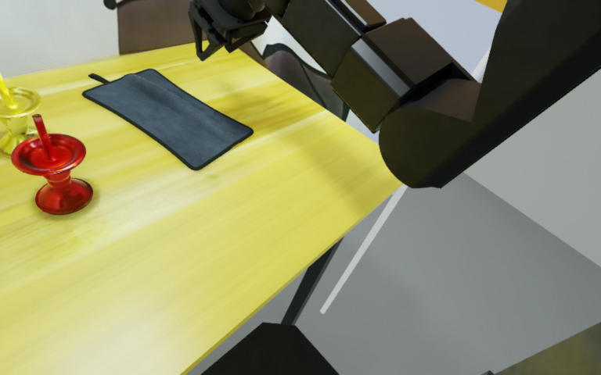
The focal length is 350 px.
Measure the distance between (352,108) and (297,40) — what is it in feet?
0.38

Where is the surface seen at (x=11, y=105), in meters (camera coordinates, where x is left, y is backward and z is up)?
(0.378, -0.456, 0.108)

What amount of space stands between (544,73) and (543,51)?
1.5 centimetres

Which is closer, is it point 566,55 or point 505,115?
point 566,55

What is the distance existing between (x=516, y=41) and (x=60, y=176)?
48.7 cm

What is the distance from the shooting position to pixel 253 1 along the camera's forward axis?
0.46 m

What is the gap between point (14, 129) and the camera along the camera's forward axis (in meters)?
0.47

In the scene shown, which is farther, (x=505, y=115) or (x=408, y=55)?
(x=408, y=55)

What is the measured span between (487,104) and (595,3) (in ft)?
0.30

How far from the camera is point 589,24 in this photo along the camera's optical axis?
0.729 ft

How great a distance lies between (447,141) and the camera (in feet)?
1.10

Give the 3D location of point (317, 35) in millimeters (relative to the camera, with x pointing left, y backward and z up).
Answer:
(-19, -404, 176)

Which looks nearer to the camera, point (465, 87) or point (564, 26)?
point (564, 26)

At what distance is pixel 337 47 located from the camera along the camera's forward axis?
39.3cm

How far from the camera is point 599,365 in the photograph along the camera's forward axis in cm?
15.1

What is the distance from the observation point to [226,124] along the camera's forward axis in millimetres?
640

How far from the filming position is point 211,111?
0.66 m
